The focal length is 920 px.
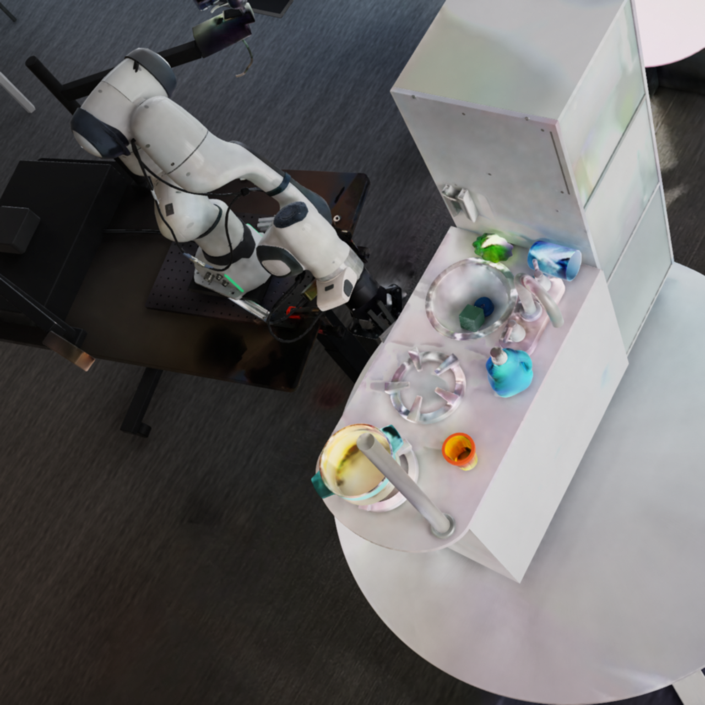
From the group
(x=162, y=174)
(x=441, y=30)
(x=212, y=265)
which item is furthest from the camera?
(x=212, y=265)

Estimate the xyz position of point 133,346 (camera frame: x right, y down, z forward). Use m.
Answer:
(-0.560, -0.016, 2.354)

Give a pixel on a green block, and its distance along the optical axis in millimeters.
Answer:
[473,320], 1634 millimeters

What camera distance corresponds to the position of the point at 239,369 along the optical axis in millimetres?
2197

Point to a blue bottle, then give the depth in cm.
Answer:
[513,381], 147.2 cm

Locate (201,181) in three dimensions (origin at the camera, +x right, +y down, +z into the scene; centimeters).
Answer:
(-26.8, -30.5, 163.8)

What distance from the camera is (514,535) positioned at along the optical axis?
5.394ft

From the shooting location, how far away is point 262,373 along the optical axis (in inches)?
85.31

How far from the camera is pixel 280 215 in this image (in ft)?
5.501

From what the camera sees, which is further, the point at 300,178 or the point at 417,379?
the point at 300,178

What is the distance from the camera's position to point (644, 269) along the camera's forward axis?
1.799 metres

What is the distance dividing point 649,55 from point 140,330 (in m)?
1.709

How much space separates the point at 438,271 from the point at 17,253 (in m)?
1.379

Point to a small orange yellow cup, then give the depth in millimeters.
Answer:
(465, 454), 1499 millimeters

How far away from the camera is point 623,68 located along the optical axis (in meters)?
1.396

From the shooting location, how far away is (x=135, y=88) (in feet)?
5.350

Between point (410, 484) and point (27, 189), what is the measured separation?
181.8 cm

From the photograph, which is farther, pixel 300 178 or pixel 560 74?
pixel 300 178

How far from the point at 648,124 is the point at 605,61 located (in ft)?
0.868

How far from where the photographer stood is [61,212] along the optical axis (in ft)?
8.356
